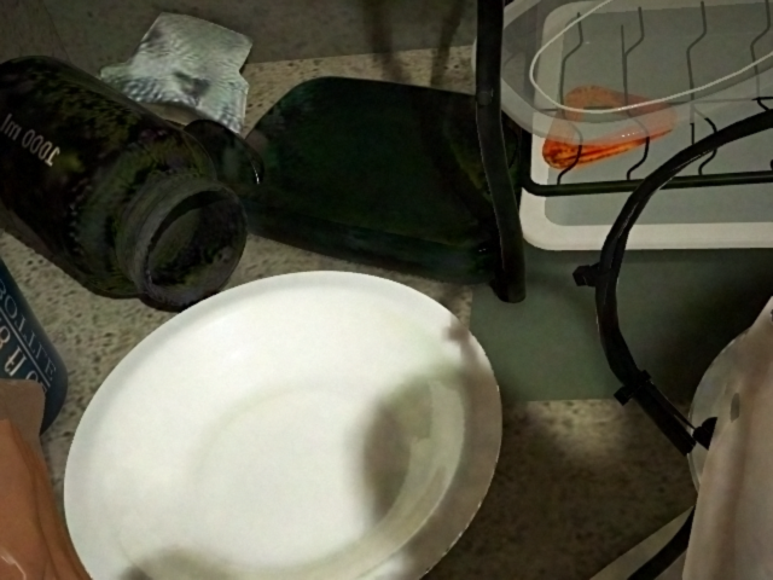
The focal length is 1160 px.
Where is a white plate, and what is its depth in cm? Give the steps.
Position in the image: (312, 470)
Endpoints: (78, 425), (502, 425)
Size in pixels = 502 − 78 = 424 px
True size ≈ 22.7 cm
Depth = focal length × true size ÷ size in pixels = 1160 × 22.7 ÷ 424 = 62.1 cm
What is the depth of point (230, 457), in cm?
63.1
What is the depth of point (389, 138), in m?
0.757
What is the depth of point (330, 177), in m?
0.736
